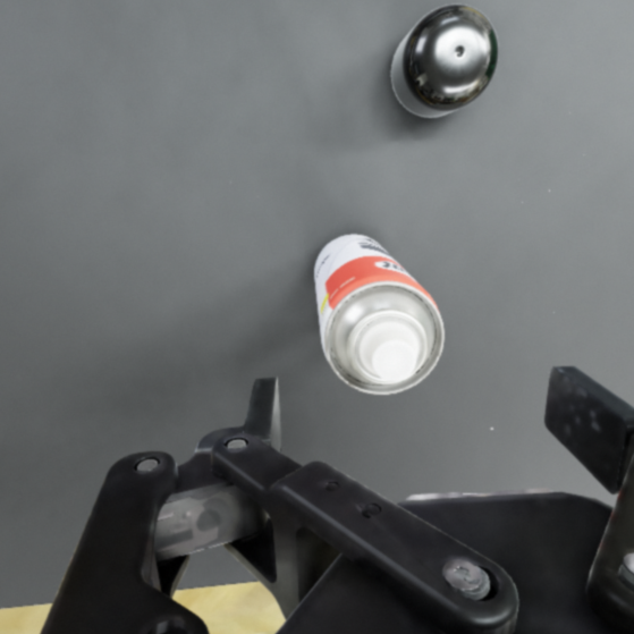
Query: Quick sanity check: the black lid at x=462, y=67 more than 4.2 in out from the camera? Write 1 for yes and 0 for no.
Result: 1
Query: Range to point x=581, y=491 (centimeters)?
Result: approx. 39.9 cm
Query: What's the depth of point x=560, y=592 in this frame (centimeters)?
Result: approx. 7.1 cm
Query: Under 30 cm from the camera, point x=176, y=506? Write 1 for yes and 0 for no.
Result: 1
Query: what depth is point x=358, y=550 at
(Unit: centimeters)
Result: approx. 7.4 cm
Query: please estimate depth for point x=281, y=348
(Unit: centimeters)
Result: approx. 35.5 cm
